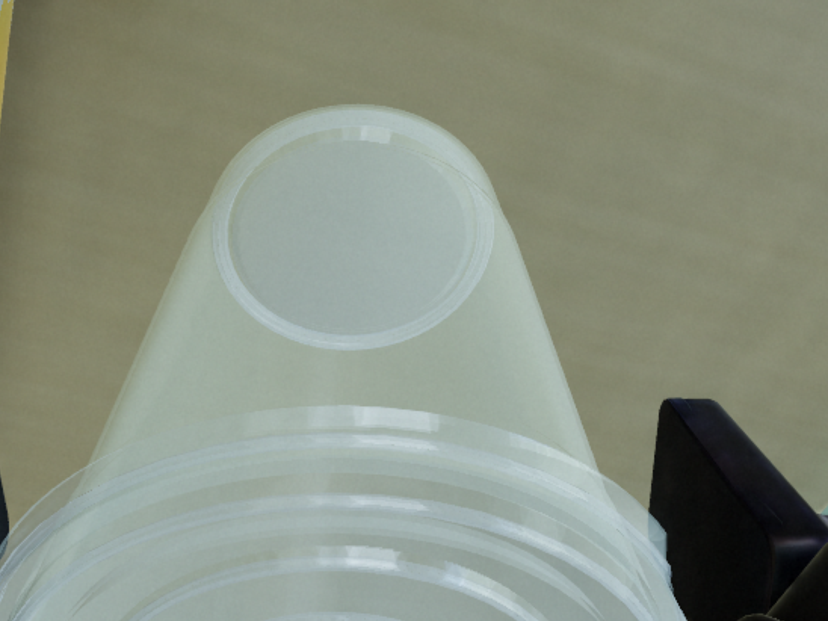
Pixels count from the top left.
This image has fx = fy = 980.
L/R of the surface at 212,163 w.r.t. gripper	left
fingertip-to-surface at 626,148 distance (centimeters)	10.7
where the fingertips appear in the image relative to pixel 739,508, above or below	above
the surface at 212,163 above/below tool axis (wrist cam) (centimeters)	up 2.5
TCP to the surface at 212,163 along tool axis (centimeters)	8.3
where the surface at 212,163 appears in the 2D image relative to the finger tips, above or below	above
